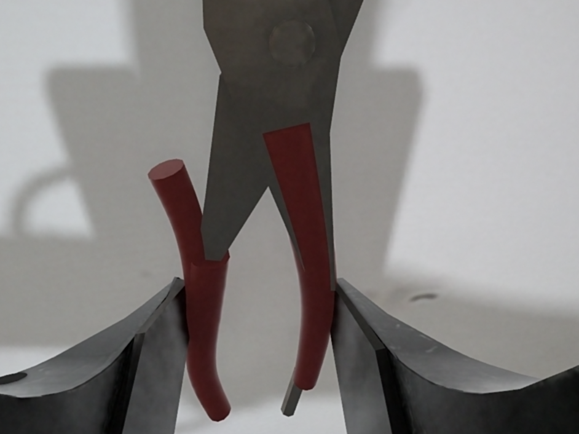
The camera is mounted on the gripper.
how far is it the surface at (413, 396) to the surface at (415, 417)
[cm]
0.4 centimeters
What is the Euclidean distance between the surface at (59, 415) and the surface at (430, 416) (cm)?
5.4 centimeters
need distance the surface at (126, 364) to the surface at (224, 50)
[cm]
6.8 centimeters
